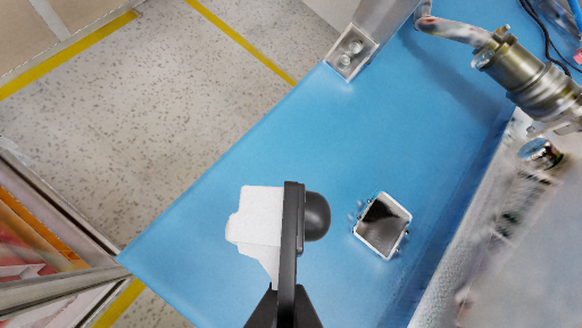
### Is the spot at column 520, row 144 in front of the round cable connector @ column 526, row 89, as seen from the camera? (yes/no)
No.

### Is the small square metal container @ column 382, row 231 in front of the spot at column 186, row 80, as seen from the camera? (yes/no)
Yes.

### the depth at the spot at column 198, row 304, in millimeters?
201 mm.

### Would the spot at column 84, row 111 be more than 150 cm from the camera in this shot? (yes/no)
No.

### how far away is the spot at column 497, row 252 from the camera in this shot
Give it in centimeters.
23.4 cm.

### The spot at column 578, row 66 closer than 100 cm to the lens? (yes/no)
Yes.

